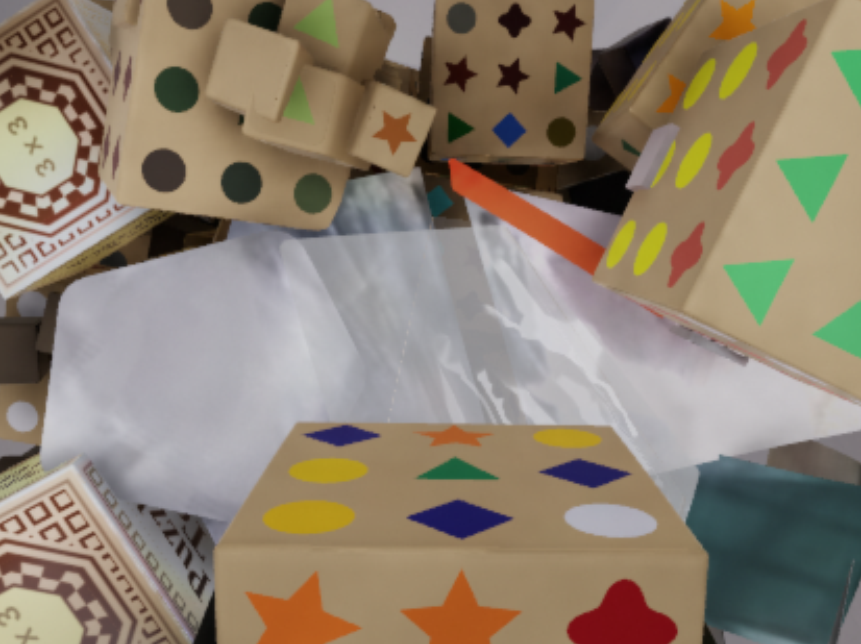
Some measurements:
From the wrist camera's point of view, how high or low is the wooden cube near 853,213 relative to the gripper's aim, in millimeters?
59 mm up
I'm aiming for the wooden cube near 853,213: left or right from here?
Right
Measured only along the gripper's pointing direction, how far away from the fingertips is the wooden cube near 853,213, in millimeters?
21 mm
